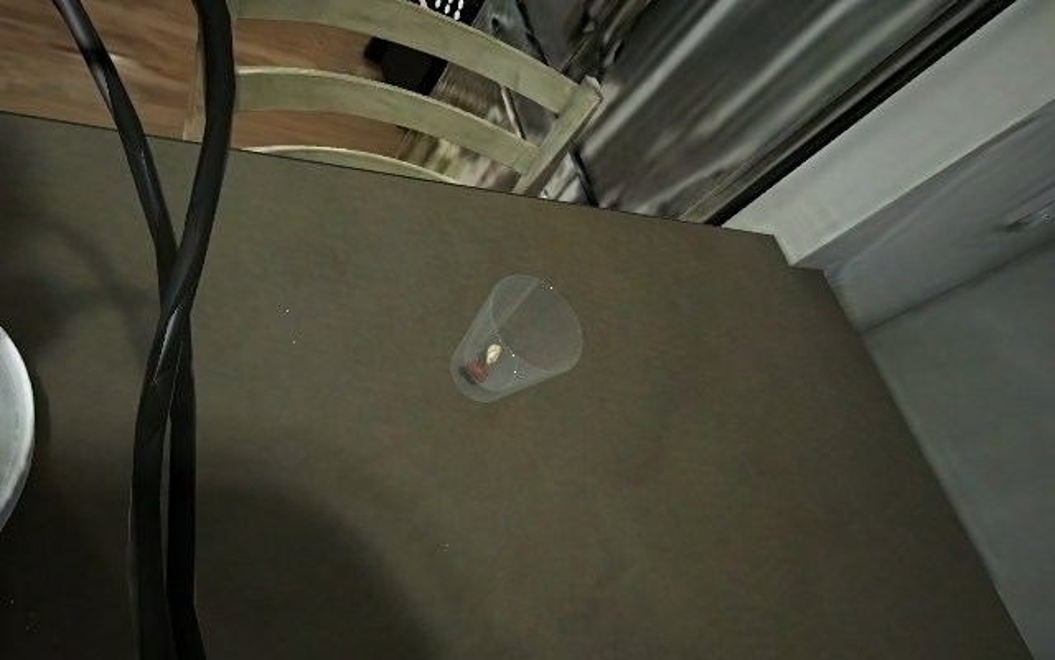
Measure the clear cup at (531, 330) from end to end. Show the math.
Real size ≈ 9.6 cm
Endpoints: (488, 402), (556, 290)
Size in pixels = √((556 − 488)² + (402 − 290)²) = 131 px
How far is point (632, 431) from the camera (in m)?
0.53
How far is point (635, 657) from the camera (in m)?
0.42
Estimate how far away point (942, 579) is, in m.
0.70
